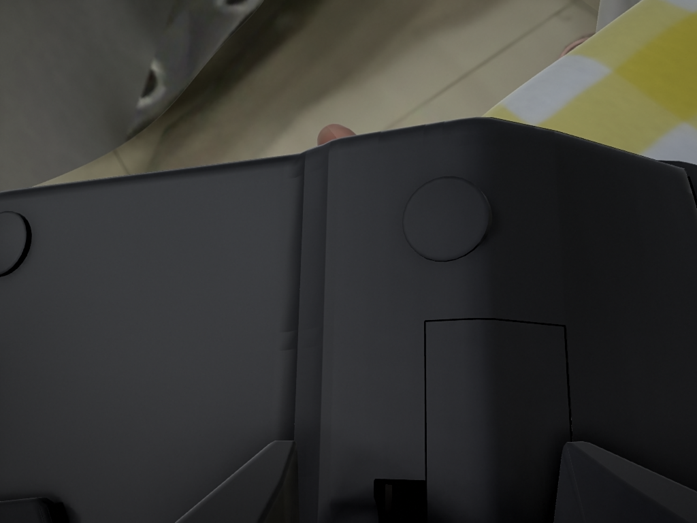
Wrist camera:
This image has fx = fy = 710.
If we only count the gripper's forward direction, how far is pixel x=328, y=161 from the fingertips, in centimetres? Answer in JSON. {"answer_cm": 3.5}
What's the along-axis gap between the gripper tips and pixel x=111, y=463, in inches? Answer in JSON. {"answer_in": 0.9}
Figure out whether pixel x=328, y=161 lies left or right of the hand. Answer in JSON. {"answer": "left"}
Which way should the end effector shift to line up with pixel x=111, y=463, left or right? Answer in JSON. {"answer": "left"}
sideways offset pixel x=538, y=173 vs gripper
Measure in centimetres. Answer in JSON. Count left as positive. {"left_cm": -1.7}
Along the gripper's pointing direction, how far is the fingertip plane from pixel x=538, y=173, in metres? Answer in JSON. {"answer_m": 0.028}
